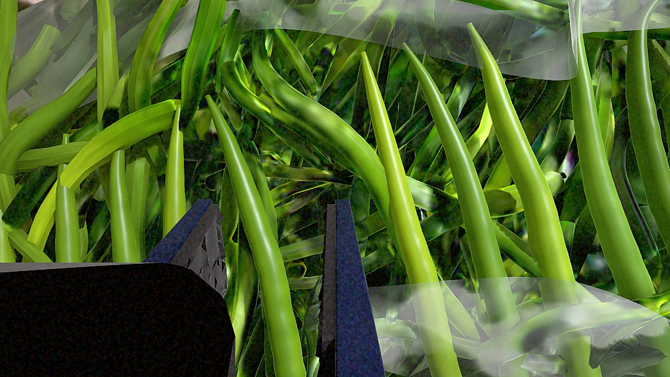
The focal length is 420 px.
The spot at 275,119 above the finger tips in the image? yes
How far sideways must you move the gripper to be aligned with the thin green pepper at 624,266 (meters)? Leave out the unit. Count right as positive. 0.13
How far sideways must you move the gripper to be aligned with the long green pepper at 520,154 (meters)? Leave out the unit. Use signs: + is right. 0.09
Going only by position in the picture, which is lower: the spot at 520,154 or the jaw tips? the jaw tips
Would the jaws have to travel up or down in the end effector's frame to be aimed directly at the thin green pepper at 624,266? down
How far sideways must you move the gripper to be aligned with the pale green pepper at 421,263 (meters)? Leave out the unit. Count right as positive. 0.05
